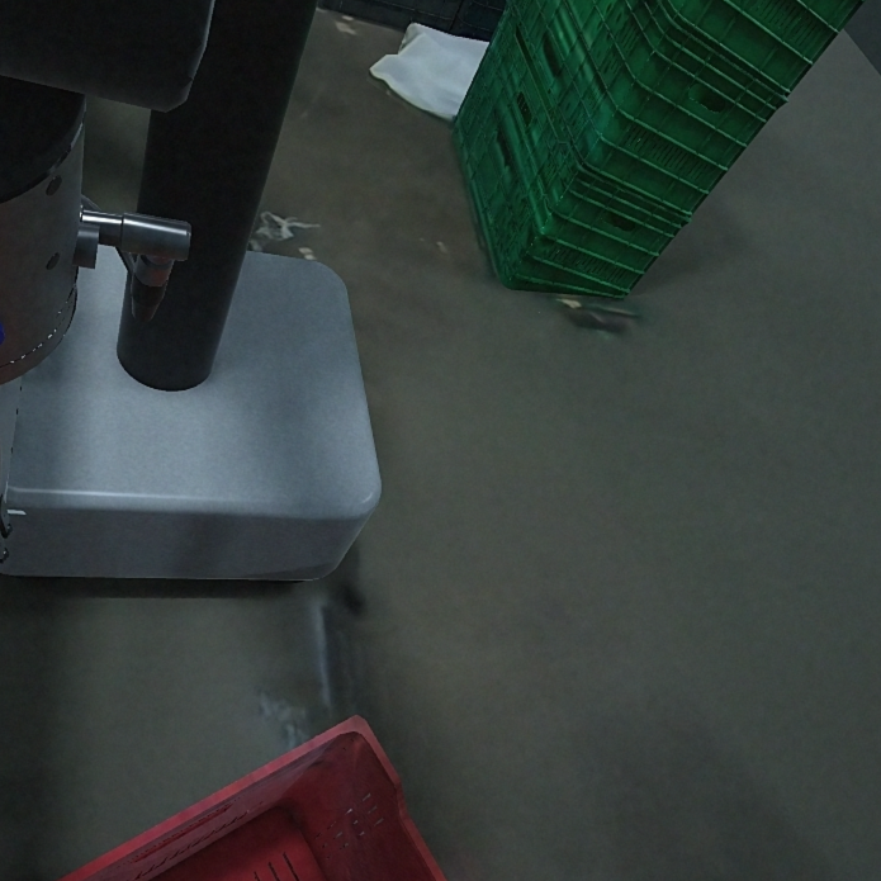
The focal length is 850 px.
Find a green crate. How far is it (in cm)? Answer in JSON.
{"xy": [559, 227], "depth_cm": 176.5}
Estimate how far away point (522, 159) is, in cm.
183.8
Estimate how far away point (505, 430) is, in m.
1.65
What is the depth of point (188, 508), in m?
1.04
